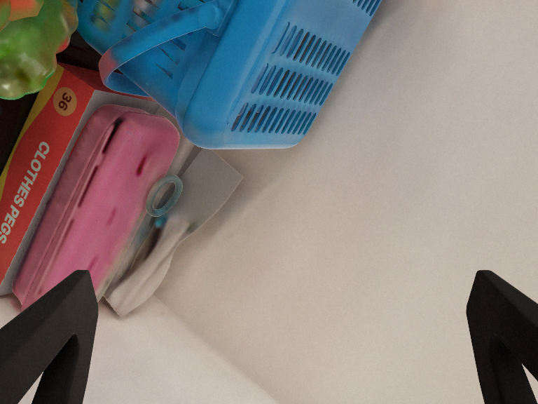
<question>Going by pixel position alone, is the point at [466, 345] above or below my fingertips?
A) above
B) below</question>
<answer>B</answer>
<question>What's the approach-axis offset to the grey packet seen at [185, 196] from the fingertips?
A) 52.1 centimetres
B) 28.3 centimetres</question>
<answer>B</answer>
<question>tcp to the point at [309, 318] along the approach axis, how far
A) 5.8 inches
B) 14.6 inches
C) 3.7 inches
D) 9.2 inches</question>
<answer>D</answer>
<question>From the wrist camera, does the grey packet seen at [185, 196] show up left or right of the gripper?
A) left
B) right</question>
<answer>A</answer>
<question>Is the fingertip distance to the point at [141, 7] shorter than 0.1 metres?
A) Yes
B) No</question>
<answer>B</answer>
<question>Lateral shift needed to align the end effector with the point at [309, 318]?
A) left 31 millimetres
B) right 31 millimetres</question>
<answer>B</answer>
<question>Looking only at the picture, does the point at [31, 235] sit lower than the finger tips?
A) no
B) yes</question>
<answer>A</answer>
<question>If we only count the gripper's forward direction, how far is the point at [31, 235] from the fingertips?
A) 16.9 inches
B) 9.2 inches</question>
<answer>B</answer>
